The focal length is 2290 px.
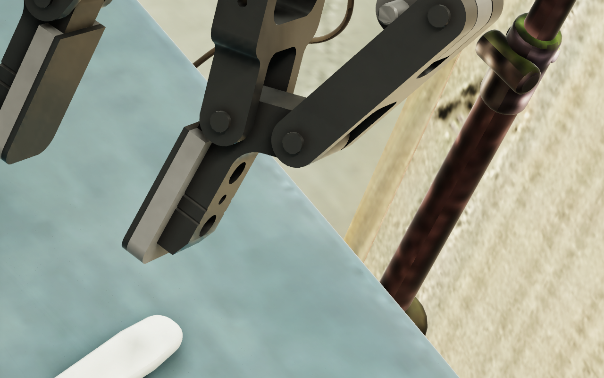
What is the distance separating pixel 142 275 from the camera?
0.73 meters

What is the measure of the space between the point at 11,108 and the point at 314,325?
206 millimetres

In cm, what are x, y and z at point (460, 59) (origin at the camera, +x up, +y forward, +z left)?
(9.4, 167.0, -11.5)

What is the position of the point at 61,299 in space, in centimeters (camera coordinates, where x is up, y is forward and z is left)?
(-3.4, 70.7, 7.4)

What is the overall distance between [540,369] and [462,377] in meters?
0.09

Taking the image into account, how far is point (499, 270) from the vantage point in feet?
5.40

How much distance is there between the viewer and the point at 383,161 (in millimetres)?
1754

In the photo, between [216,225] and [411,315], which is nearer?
[216,225]

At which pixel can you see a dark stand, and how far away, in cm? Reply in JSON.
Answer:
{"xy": [543, 35], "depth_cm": 122.4}

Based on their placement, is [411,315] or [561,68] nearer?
[411,315]

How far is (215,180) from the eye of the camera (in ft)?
1.78

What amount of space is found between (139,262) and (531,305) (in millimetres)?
914

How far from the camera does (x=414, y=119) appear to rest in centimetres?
171.7

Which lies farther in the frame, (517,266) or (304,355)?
(517,266)

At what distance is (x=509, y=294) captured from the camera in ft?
5.37

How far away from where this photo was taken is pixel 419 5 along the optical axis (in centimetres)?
50.7

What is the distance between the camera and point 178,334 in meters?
0.70

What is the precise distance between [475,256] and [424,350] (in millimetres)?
922
